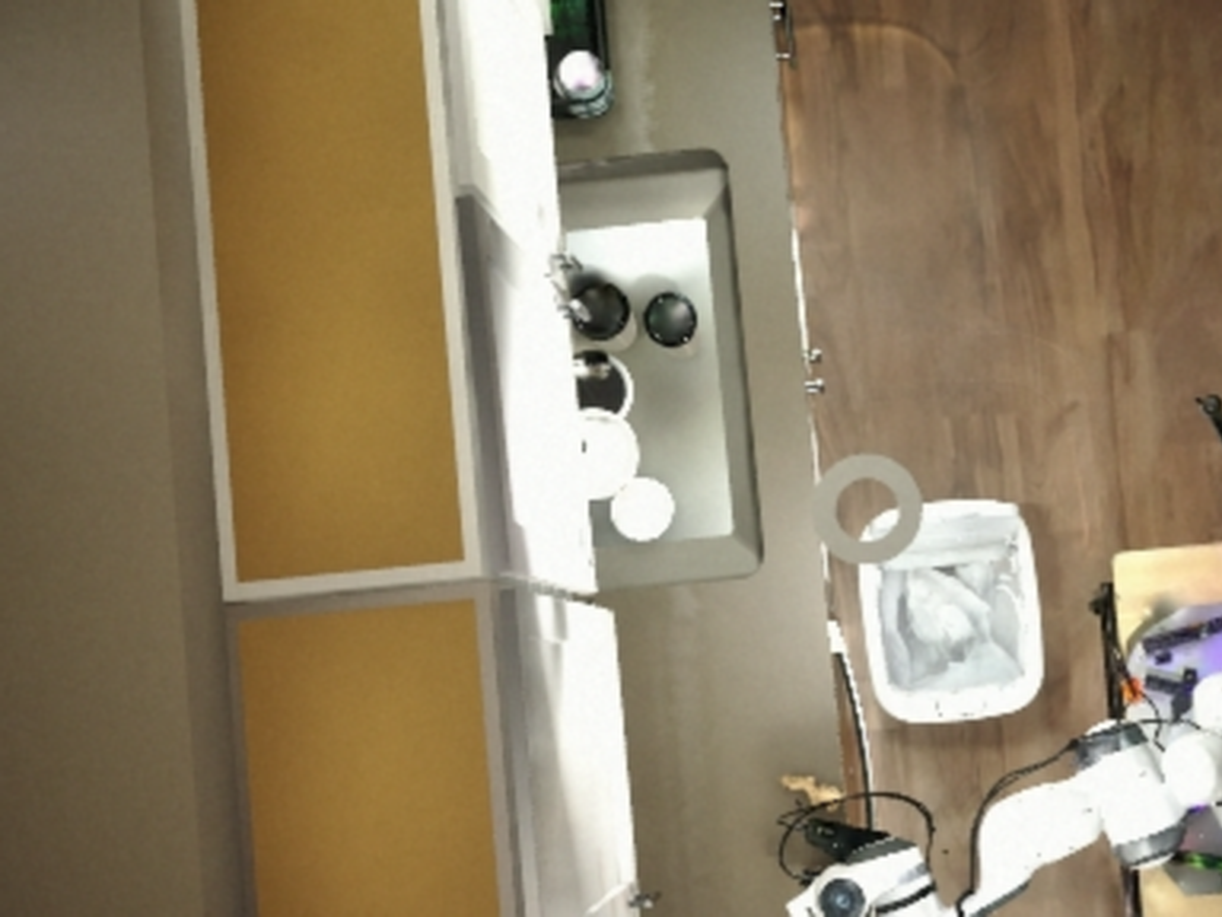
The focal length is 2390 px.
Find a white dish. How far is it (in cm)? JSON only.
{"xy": [634, 514], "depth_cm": 422.6}
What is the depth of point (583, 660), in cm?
326.9
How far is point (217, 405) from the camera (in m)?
2.68
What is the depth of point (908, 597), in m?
4.50
